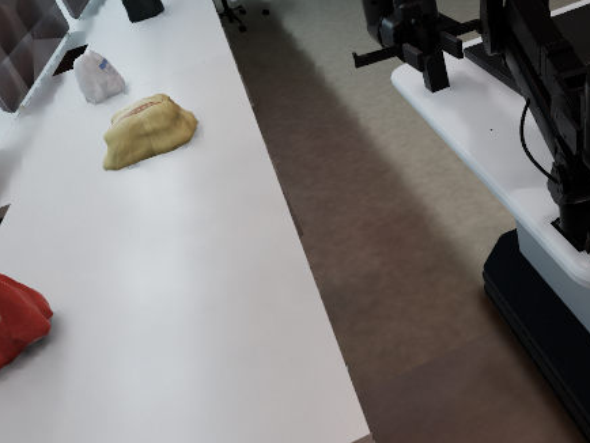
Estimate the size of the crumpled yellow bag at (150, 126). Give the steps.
Physical span ≈ 20.3 cm
Edge pixels: (106, 142), (191, 112)
Span in pixels = sqrt((191 - 106)^2 + (142 - 112)^2) = 90 px
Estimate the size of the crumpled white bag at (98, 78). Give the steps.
Physical span ≈ 14.5 cm
Edge pixels: (84, 53), (109, 99)
Span in pixels = sqrt((109 - 84)^2 + (99 - 53)^2) = 52 px
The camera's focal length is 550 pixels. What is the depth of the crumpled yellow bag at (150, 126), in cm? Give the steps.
Depth = focal length * physical span / span in pixels = 550 * 20.3 / 90 = 124.1 cm
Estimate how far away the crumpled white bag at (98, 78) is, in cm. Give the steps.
Depth = focal length * physical span / span in pixels = 550 * 14.5 / 52 = 153.4 cm
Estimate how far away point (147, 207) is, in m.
1.02
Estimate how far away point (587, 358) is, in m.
1.21
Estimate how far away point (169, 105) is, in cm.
121.0
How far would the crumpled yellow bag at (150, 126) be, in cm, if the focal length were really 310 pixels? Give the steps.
Depth = focal length * physical span / span in pixels = 310 * 20.3 / 90 = 69.9 cm
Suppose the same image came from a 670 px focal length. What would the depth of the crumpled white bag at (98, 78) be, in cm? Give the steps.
Depth = focal length * physical span / span in pixels = 670 * 14.5 / 52 = 186.8 cm
